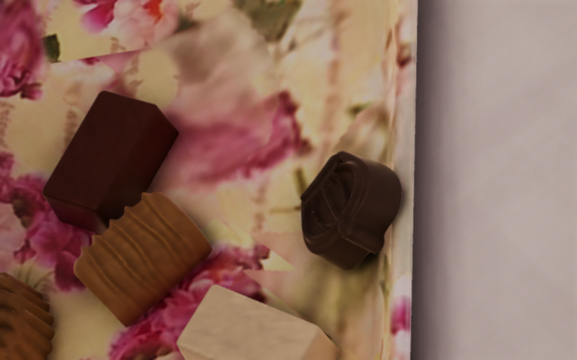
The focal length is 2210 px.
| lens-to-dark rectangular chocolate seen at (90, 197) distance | 58.1 cm |
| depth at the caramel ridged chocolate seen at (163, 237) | 56.4 cm |
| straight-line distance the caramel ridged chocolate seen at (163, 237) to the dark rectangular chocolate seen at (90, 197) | 2.8 cm |
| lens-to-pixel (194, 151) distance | 59.6 cm |
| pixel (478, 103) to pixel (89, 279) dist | 11.1 cm |
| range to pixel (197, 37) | 61.7 cm |
